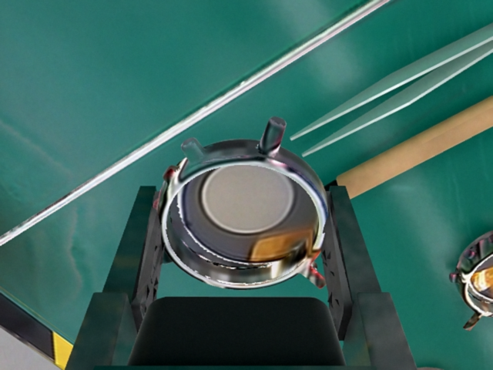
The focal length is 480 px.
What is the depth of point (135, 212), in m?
0.128
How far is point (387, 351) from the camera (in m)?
0.092
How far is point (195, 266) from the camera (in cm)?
14.1
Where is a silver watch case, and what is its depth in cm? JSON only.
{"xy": [263, 234], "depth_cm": 14.1}
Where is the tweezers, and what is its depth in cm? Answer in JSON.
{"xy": [462, 60], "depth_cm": 15.3}
